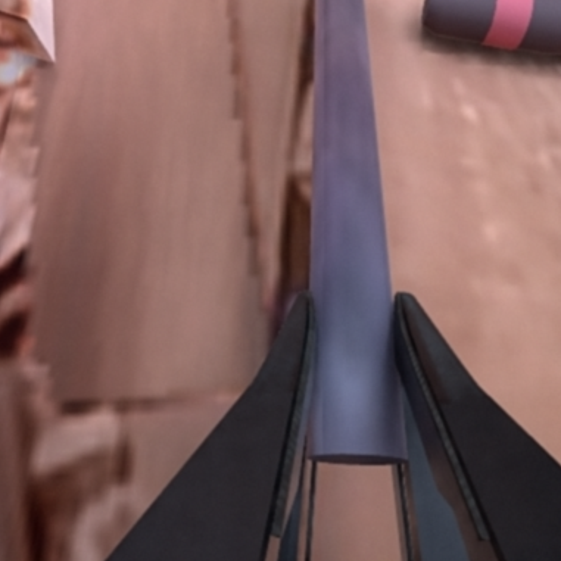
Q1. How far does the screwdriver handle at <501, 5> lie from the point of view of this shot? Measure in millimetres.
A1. The screwdriver handle at <501, 5> is at a depth of 181 millimetres.

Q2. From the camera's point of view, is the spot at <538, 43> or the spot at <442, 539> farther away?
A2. Given the spot at <442, 539> and the spot at <538, 43>, the farther one from the lens is the spot at <538, 43>.

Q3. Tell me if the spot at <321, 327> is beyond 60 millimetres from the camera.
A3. yes

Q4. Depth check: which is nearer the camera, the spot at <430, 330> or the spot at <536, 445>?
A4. Of the two, the spot at <430, 330> and the spot at <536, 445>, the one nearest the camera is the spot at <536, 445>.

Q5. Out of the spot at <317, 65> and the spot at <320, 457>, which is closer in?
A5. The spot at <317, 65> and the spot at <320, 457> differ in depth, and the closer of them is the spot at <320, 457>.

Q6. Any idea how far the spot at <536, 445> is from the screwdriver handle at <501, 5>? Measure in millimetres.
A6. Measured point to point, the spot at <536, 445> and the screwdriver handle at <501, 5> are 201 millimetres apart.

